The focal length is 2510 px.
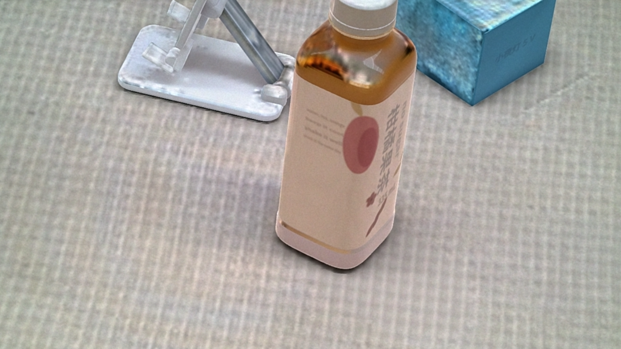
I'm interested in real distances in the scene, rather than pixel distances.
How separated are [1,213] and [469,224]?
0.946 feet

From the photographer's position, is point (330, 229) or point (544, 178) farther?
point (544, 178)

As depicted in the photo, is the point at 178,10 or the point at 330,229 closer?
the point at 330,229

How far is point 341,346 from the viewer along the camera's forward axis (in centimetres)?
146.4

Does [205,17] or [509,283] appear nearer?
[509,283]

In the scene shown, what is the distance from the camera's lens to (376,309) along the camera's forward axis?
1.491 metres

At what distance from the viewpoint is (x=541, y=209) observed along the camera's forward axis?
1574mm

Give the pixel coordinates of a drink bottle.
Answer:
(373, 85)

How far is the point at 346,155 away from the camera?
1.454 meters

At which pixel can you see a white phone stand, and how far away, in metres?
(159,73), 1.628 metres

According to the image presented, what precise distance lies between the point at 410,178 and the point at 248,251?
12.9 centimetres

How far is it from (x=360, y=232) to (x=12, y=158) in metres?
0.231

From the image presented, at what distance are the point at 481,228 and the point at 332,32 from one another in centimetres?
19.3

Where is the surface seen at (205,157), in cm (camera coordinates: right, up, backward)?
(-6.6, 1.1, -158.2)

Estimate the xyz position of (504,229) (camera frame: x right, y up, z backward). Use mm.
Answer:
(120, -34, -1556)

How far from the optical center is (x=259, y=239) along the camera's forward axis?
152.9 cm

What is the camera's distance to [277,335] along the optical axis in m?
1.466

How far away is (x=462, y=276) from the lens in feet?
4.987

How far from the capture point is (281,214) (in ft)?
4.965
